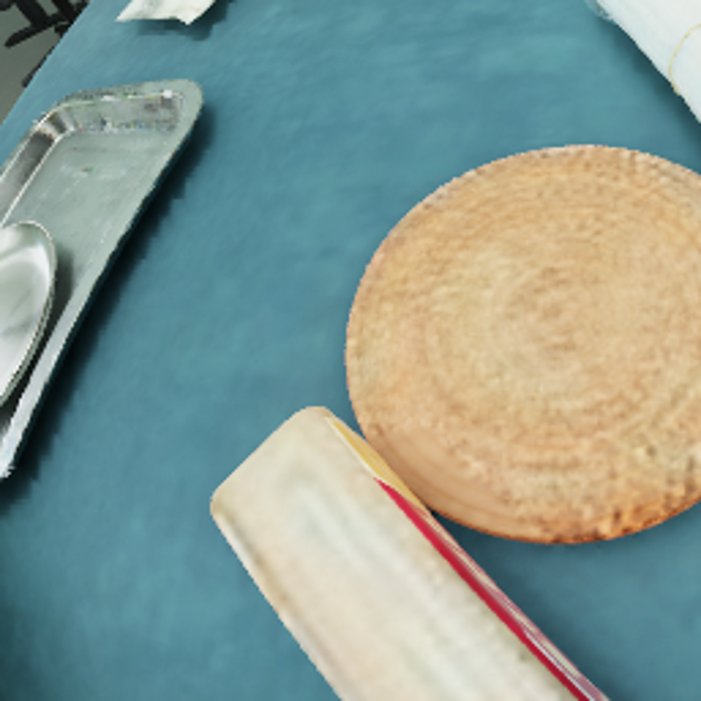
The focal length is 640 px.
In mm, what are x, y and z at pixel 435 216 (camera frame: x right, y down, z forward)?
(32, -51, 243)

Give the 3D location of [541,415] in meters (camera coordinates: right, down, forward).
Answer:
(0.059, 0.020, 0.192)

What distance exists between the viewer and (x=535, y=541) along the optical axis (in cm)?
17.8

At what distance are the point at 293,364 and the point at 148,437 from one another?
7.2 centimetres

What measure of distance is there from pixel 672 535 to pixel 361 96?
0.804 feet

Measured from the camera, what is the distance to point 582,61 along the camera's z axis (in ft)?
0.863

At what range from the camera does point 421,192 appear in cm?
26.1

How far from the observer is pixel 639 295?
196mm

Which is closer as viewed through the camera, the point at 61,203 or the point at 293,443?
the point at 293,443

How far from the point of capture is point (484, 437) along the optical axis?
0.645 ft

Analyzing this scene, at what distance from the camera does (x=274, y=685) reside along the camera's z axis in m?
0.196

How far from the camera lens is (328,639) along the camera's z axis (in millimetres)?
148

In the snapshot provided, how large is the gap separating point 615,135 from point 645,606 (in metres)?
0.183

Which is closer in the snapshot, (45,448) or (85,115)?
(45,448)

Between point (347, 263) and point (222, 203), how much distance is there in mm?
87

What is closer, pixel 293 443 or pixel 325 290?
pixel 293 443

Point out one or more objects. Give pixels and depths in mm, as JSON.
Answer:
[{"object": "beige bottle", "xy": [415, 642], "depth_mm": 139}, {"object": "round woven mat", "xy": [601, 353], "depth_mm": 193}]

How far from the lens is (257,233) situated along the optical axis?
0.942ft
